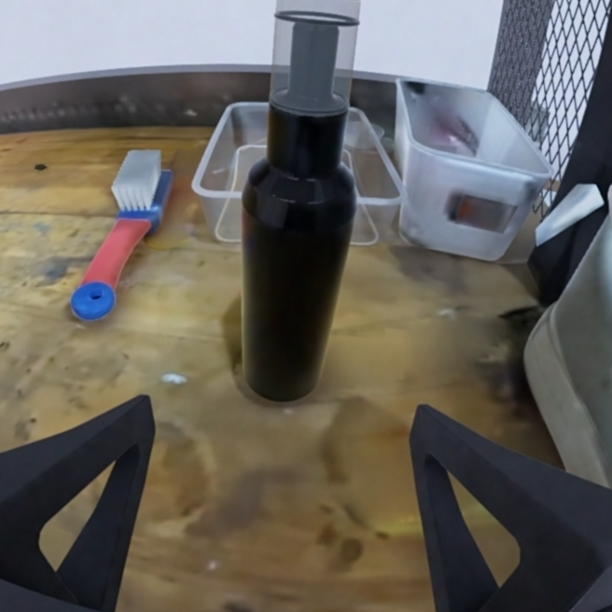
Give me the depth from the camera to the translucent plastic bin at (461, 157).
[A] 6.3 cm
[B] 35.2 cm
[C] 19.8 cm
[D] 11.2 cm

[C]

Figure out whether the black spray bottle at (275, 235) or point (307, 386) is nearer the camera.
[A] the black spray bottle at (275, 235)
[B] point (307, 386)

[A]

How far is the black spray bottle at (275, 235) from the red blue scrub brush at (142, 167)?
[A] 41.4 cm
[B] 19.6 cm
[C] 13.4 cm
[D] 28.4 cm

[B]

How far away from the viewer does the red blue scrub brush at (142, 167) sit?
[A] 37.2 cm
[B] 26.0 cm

[B]

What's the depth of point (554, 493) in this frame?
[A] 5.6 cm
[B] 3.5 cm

[A]

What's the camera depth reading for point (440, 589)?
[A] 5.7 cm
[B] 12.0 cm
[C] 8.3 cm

[C]

